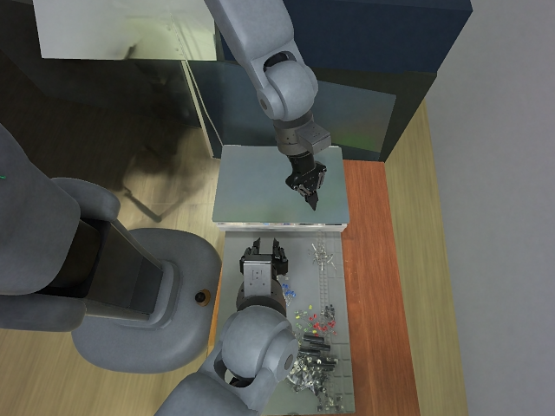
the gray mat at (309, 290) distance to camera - 711 millimetres.
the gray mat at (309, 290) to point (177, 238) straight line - 742 millimetres.
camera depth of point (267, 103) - 487 millimetres.
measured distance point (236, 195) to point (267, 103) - 304 millimetres.
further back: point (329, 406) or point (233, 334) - Point (329, 406).
